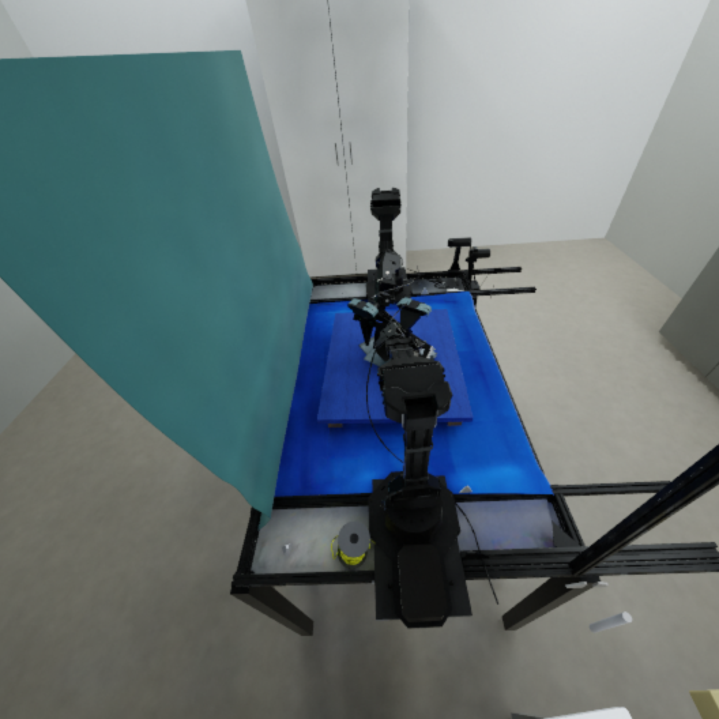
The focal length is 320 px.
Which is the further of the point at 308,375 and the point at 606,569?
the point at 308,375

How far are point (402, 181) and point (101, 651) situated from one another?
2.892m

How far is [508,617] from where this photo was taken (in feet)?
3.776

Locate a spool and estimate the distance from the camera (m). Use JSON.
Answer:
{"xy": [354, 557], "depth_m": 0.678}

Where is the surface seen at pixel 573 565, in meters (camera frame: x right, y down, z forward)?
(0.439, 0.415, 0.669)

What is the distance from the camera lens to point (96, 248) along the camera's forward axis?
0.409 metres

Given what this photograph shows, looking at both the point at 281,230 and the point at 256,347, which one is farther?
the point at 281,230

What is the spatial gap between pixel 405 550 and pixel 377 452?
27.3 cm

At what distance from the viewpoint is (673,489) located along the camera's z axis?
1.342 ft

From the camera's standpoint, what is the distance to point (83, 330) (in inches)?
15.45

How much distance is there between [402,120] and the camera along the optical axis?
204.3 cm

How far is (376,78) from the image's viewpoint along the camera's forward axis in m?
1.888

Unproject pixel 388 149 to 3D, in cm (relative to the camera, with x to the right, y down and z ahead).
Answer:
(21.2, -149.0, 216.6)

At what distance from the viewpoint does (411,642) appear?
1211 mm

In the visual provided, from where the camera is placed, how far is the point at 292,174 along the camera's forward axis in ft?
7.545

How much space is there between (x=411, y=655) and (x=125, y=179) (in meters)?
1.560

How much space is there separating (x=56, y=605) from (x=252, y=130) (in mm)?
1934

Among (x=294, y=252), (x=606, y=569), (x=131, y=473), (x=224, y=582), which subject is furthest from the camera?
(x=131, y=473)
